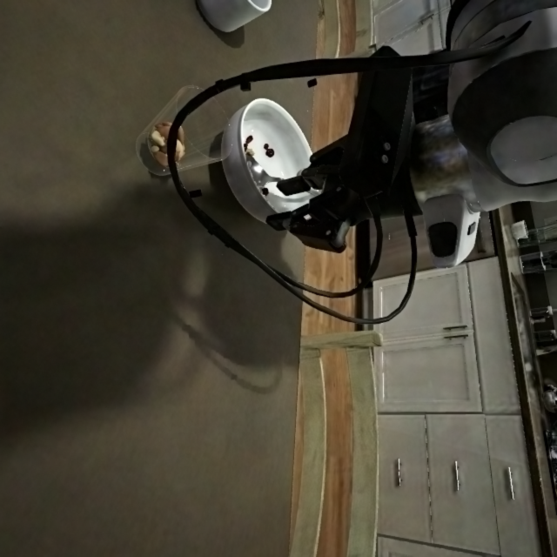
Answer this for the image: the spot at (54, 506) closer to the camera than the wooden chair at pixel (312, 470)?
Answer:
Yep
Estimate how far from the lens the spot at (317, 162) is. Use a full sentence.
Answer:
Along the camera's viewing axis, the spot at (317, 162) is 47.8 centimetres out.
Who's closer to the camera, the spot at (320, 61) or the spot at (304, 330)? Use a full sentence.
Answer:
For the spot at (320, 61) versus the spot at (304, 330), closer to the camera is the spot at (320, 61).
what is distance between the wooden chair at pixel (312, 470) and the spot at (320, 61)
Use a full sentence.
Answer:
The distance of the wooden chair at pixel (312, 470) from the spot at (320, 61) is about 70.4 centimetres.
